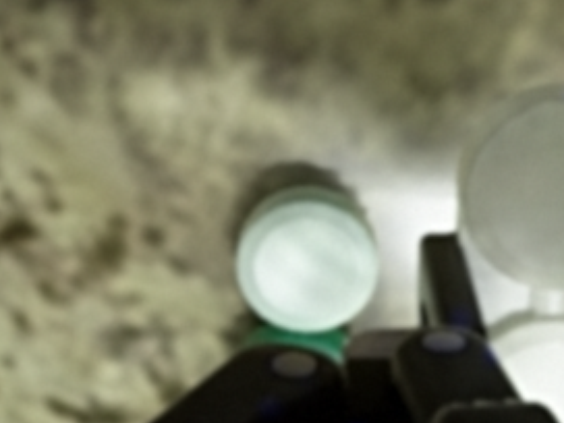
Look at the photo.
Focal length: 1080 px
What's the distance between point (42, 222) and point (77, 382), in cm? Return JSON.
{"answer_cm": 4.0}

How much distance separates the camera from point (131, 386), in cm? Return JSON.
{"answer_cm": 25.4}

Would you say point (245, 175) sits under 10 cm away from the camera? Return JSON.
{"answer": false}

